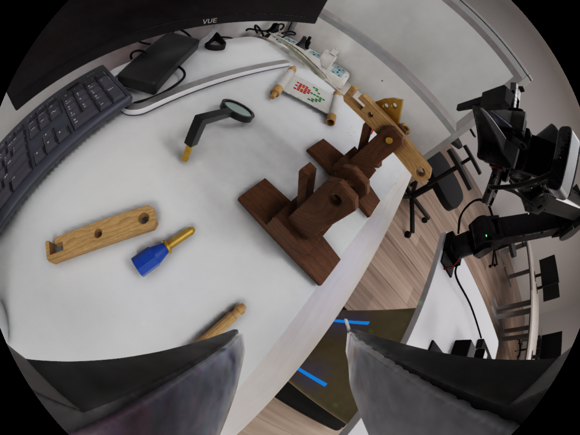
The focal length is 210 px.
the blue handled peg near 152,257 z distance from camera (meters) = 0.150
estimated 3D distance, the cloth scroll near 304,94 to the blue handled peg near 152,257 (meters) = 0.327
the black keyboard near 73,114 z distance from camera (meters) = 0.136
the cloth scroll near 304,94 vs the side bar near 90,241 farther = cloth scroll
